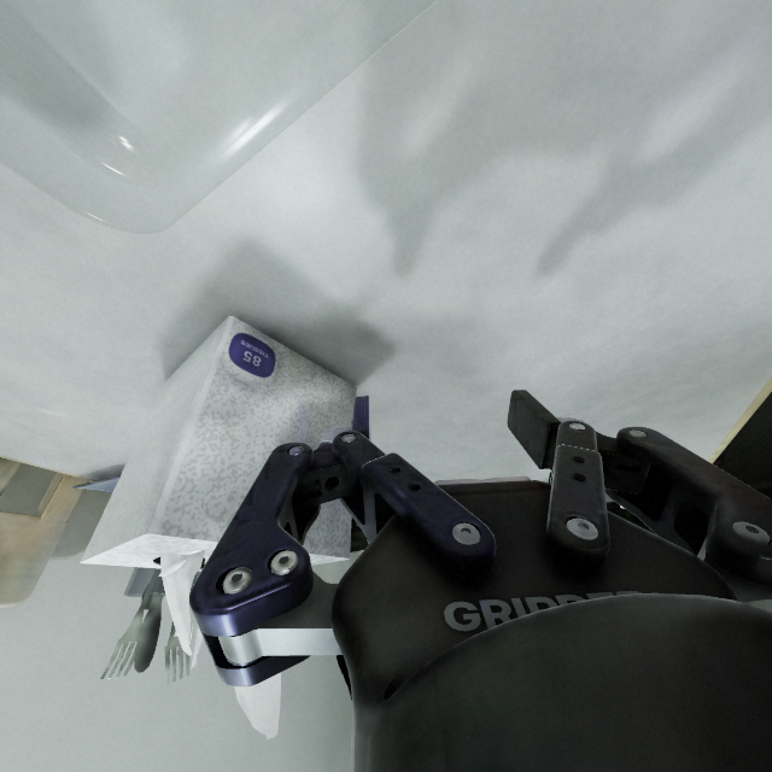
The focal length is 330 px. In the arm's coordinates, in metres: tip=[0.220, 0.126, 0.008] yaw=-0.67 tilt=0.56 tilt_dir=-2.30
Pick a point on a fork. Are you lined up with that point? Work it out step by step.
Fork: at (133, 637)
Spot straight below the gripper: (424, 314)
Gap right in the image ≈ -0.290 m
Gap up in the image ≈ -0.282 m
Image right, in the arm's axes = (cos(yaw), sin(yaw)) = (cos(-0.67), sin(-0.67)) = (0.784, -0.621)
Image up, in the arm's axes = (-sin(yaw), cos(yaw)) = (0.621, 0.784)
Move = gap right × image right + gap up × image up = -0.290 × (0.784, -0.621) + (-0.282) × (0.621, 0.784) = (-0.402, -0.041) m
Target = tip + move = (0.220, 0.126) + (-0.402, -0.041) = (-0.182, 0.085) m
Distance to move = √((-0.402)² + (-0.041)²) = 0.404 m
Lined up (within 0.02 m)? 0.404 ≥ 0.02, so no
